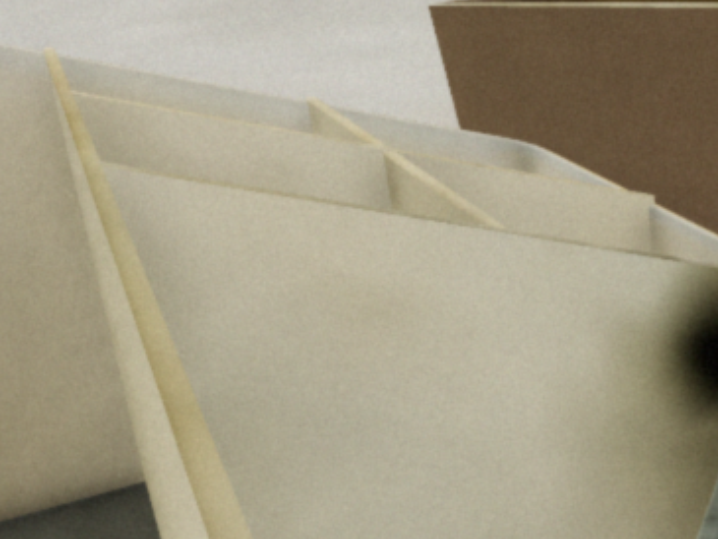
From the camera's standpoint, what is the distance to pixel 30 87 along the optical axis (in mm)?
273

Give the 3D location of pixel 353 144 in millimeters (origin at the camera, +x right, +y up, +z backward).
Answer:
(-1, 21, -231)

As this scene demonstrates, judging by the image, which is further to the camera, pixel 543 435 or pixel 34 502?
pixel 34 502

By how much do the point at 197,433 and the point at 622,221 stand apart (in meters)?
0.174

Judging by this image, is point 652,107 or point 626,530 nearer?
point 626,530

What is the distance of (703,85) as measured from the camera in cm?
36.4

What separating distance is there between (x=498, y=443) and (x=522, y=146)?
12.7 cm

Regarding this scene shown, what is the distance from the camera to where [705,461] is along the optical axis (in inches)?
7.80

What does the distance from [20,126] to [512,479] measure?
0.136 m

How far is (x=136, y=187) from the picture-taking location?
16.5 cm

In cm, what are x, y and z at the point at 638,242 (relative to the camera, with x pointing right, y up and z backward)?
(5.2, 0.5, -25.1)

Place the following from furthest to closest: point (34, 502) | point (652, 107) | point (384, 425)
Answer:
point (652, 107), point (34, 502), point (384, 425)

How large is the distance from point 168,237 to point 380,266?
28mm

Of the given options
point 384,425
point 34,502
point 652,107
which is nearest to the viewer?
point 384,425

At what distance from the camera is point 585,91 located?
1.335ft

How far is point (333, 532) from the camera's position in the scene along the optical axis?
0.185 metres

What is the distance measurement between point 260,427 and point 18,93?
0.122 meters

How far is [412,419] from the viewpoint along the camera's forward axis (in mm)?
184

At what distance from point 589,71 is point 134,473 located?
0.187 meters

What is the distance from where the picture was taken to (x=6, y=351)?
285 millimetres

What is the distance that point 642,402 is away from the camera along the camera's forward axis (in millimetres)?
192

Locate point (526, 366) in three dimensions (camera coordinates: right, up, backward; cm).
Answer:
(2.3, -1.3, -18.6)
